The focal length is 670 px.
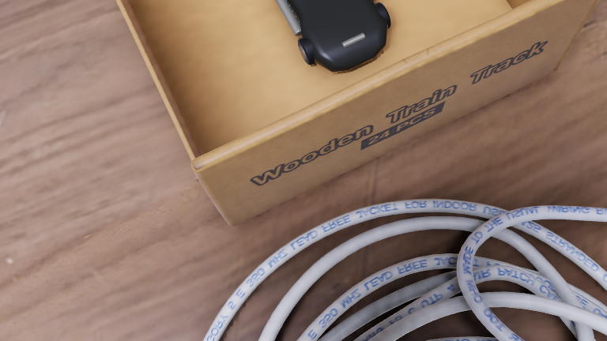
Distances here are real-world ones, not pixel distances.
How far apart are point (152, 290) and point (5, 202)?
66 mm

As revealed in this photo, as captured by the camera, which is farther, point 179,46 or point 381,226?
point 179,46

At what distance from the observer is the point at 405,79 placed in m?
0.195

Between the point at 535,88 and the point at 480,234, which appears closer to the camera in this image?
the point at 480,234

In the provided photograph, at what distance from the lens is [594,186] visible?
248mm

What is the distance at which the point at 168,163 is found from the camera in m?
0.255

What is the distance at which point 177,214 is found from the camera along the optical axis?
0.249 meters

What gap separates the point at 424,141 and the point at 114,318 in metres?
0.131

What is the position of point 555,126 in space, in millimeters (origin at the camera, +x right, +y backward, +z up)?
(96, -255, 17)

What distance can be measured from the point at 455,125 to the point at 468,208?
1.37 inches

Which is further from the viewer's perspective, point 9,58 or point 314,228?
point 9,58

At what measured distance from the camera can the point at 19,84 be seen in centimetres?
26.7

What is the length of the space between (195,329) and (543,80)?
162mm

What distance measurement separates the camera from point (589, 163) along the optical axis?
0.821 ft

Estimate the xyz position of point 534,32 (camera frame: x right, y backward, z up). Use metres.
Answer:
(0.072, -0.210, 0.043)

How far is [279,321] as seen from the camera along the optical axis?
8.94 inches

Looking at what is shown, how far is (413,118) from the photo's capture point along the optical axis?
0.752ft
